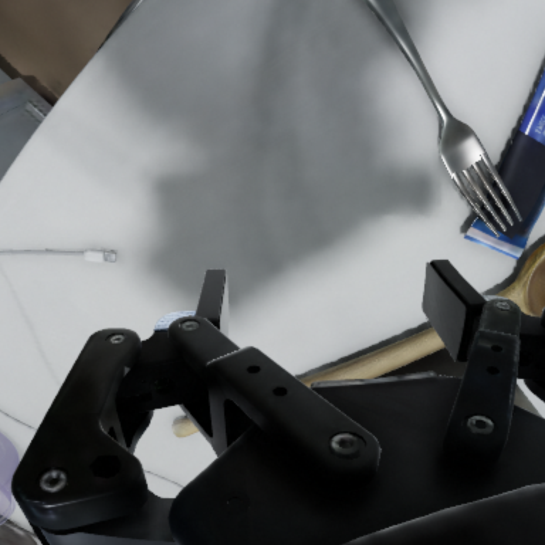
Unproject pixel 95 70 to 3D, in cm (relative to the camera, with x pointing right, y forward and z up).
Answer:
(-8.8, 19.8, 10.1)

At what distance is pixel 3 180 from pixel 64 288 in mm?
79

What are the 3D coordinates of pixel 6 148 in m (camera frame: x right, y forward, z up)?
(-0.487, 0.702, 0.220)

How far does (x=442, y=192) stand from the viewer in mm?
245

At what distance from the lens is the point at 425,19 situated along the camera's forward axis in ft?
0.633

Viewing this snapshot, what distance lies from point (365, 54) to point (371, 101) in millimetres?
25

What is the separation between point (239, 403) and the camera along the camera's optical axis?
0.289 feet

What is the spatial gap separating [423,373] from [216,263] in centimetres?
17.9

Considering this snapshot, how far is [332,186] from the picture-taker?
9.45 inches

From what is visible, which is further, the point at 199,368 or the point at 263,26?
the point at 263,26

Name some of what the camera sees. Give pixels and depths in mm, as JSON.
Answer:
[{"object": "metal fork", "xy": [460, 151], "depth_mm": 229}]

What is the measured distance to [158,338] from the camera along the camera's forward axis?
4.72 inches

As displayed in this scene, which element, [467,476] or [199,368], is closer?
[467,476]

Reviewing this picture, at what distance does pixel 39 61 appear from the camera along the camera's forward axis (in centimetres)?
97.0

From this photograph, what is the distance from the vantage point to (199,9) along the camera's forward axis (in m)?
0.186

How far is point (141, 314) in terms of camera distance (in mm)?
280

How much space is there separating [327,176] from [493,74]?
4.35 inches
